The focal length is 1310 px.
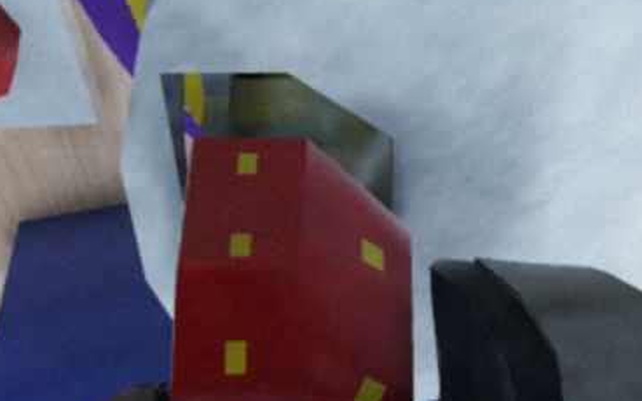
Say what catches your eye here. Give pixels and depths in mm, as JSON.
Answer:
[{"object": "strawberry", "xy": [307, 393], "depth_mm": 101}]

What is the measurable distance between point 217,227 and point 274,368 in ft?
0.043

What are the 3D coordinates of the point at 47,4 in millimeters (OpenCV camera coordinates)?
(-59, -42, 287)

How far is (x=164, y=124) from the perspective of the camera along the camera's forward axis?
12.4cm

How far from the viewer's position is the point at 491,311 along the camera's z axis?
83 mm

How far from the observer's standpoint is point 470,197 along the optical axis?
13.1cm

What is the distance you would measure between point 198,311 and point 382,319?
16mm

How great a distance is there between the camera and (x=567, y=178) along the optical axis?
12.8cm

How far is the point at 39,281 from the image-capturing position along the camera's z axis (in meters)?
0.338

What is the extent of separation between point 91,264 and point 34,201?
2.7cm

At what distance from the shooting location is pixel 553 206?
13.1 centimetres

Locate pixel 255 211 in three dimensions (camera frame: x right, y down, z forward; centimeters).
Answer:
(-0.5, 0.1, 10.8)

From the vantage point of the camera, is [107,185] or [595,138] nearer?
[595,138]

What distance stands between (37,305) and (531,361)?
10.58 inches

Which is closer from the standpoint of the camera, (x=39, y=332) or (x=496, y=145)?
(x=496, y=145)

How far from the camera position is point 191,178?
11.1 cm

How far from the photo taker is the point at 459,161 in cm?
12.7

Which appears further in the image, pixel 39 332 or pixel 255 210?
pixel 39 332
